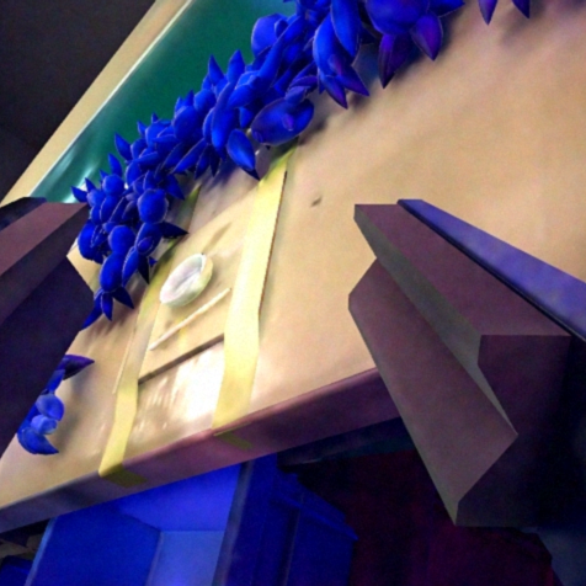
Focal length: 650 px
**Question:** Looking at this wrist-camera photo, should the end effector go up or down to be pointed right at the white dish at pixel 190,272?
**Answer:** Down.

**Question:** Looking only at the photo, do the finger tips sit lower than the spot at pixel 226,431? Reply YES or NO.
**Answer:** NO.

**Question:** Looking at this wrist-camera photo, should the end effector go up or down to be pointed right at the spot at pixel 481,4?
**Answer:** Up.

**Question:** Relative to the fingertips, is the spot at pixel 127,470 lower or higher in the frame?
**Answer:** Lower.

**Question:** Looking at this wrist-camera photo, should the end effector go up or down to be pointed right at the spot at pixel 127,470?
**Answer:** Down.

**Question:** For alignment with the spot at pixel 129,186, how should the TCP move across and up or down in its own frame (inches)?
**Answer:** Left 3.1 in / down 1.9 in.

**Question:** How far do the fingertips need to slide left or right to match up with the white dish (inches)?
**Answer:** Left 1.0 in.

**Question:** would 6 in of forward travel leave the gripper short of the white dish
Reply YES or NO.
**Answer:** YES.

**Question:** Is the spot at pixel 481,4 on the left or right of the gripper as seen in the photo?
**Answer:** Right.

